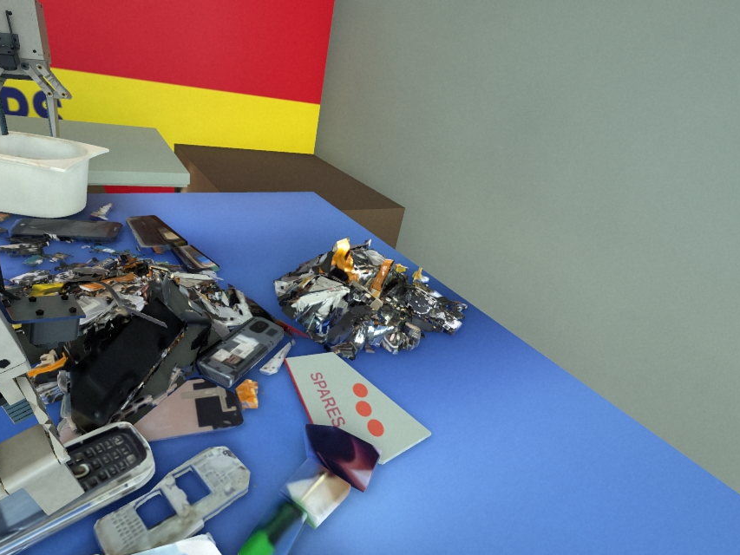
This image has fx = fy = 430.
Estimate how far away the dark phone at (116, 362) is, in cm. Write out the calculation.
Actual size ≈ 13.9 cm
Opposite edges: (71, 416), (165, 306)
Size in pixels = sqrt((165 - 71)^2 + (416 - 306)^2) = 145 px
Distance from the camera = focal length * actual size / size in pixels = 430 * 13.9 / 145 = 41.2 cm
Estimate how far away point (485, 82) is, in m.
1.073
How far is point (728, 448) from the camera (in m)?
0.752
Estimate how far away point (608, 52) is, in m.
0.835
